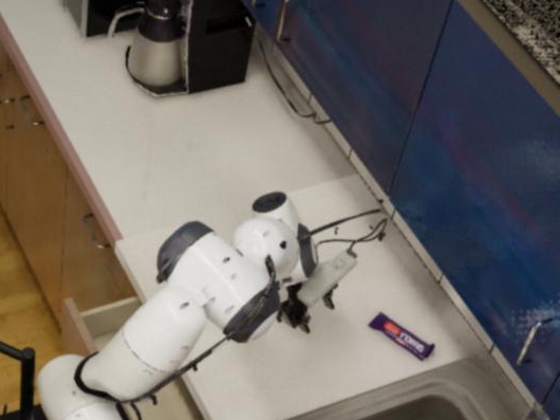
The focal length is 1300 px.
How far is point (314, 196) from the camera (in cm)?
302.6
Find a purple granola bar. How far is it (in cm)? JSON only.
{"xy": [425, 351], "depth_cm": 273.2}
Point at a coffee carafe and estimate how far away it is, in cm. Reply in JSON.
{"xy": [152, 53], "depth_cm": 314.7}
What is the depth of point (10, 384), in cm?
363.3
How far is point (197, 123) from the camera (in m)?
3.156
